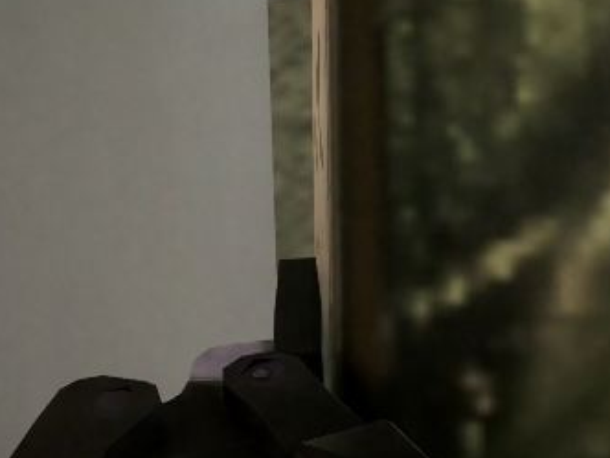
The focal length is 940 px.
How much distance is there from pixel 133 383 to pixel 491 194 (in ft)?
0.172

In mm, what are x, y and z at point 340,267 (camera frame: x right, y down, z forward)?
(5, 5, 127)

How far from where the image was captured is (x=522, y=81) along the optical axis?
4.93 inches

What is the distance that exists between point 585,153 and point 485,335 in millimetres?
28

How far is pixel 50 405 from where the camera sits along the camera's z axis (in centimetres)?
11.5

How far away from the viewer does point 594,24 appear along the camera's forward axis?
126 millimetres

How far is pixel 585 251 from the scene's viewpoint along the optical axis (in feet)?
0.405

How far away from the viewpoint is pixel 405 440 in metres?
0.099

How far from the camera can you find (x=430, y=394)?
4.76 inches

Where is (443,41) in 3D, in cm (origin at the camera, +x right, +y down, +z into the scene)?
(1.8, -2.5, 12.5)

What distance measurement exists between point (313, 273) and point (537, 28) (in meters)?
0.055

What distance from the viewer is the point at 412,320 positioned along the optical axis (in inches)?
4.79

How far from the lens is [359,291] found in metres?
0.124

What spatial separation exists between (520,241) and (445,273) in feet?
0.036

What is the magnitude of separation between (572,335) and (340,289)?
3.1cm

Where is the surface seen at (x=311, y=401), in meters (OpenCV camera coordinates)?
(0.001, 0.021, 0.114)

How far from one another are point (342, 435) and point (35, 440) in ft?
0.117

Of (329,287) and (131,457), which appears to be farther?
(329,287)

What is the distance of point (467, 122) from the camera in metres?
0.124
